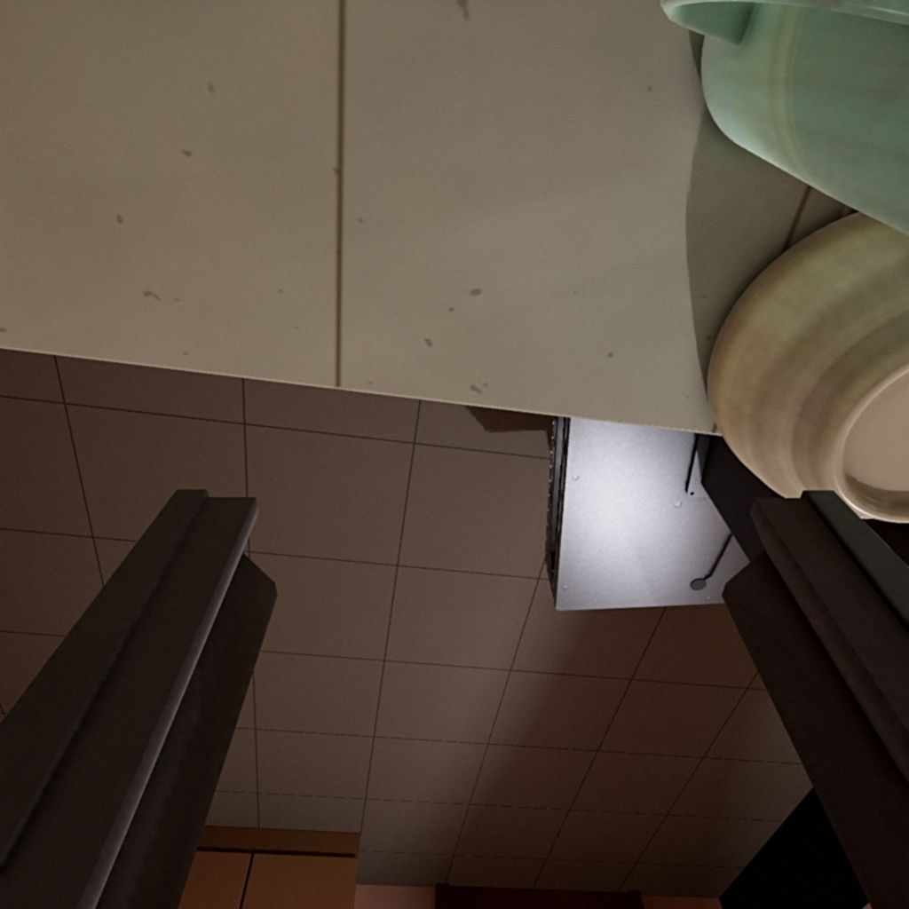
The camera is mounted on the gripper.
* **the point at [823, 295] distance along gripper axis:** 22.1 centimetres
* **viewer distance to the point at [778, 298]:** 33.6 centimetres
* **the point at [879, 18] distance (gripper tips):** 14.1 centimetres
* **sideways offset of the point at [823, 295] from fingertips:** Right 18.1 centimetres
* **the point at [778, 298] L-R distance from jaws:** Right 16.9 centimetres
